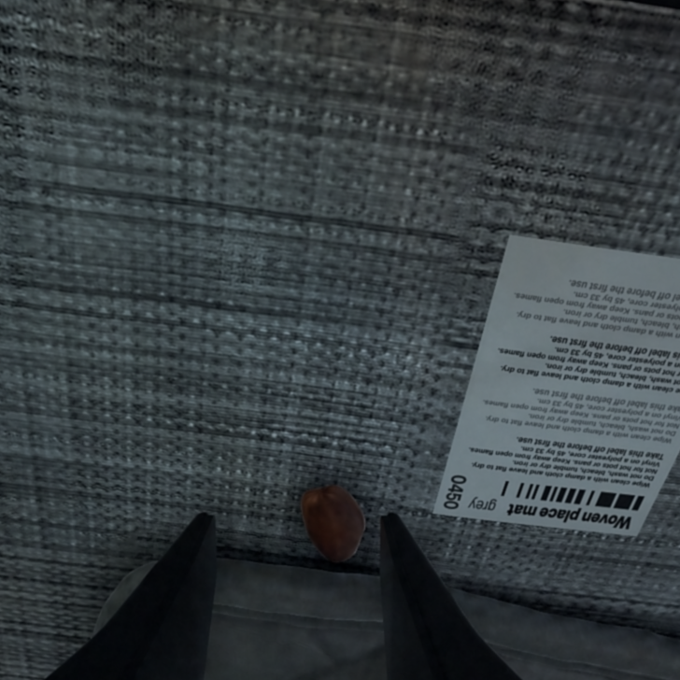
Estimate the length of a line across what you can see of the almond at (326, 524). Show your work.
Actual size ≈ 1.2 cm
Edges: (306, 531), (363, 514)
Size in the image = √((363 - 306)² + (531 - 514)²) = 59 px
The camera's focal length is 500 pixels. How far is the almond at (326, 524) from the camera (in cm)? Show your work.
Distance = focal length × actual size / size in the image = 500 × 1.2 / 59 = 10.2 cm
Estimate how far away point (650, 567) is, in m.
0.111
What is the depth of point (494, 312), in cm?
8.8
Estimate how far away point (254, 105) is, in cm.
7.6
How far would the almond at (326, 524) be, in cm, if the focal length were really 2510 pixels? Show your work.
Distance = focal length × actual size / size in the image = 2510 × 1.2 / 59 = 51.1 cm
